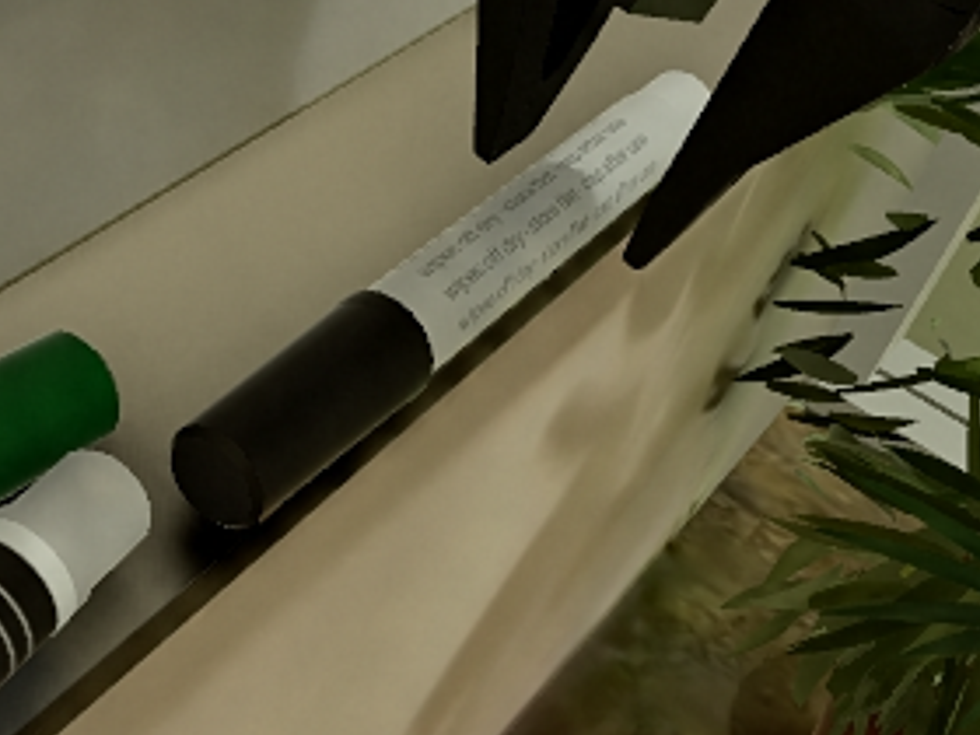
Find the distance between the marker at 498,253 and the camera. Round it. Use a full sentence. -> The picture puts the marker at 498,253 at a depth of 25 cm.
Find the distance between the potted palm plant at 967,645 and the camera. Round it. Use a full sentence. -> The picture puts the potted palm plant at 967,645 at a depth of 67 cm.
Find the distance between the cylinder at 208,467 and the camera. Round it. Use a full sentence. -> The picture puts the cylinder at 208,467 at a depth of 21 cm.
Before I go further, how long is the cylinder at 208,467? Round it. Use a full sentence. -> From one end to the other, the cylinder at 208,467 is roughly 4 cm.
